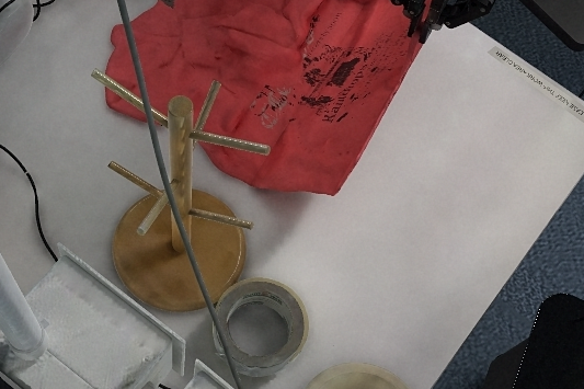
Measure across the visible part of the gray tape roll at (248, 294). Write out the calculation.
True span ≈ 10.7 cm
Edges: (248, 282), (279, 370)
Apparent span = √((279 − 248)² + (370 − 282)²) = 93 px
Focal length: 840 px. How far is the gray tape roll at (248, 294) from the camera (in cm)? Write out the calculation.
Depth = focal length × true span / apparent span = 840 × 10.7 / 93 = 96.6 cm
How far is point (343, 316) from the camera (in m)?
1.05
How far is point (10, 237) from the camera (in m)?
1.04
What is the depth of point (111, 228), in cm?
106.0
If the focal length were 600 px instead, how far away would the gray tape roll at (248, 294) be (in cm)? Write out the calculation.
Depth = focal length × true span / apparent span = 600 × 10.7 / 93 = 69.0 cm
